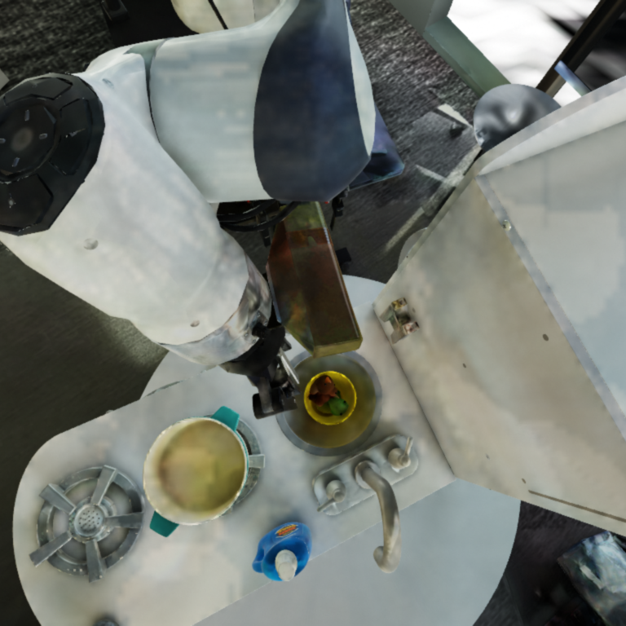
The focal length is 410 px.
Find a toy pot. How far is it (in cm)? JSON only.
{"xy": [191, 475], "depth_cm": 55.0}
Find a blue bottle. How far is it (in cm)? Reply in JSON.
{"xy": [279, 536], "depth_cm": 52.4}
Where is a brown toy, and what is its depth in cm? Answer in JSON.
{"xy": [315, 394], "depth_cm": 62.9}
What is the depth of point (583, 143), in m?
0.321
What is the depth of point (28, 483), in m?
0.552
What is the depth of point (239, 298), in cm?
26.4
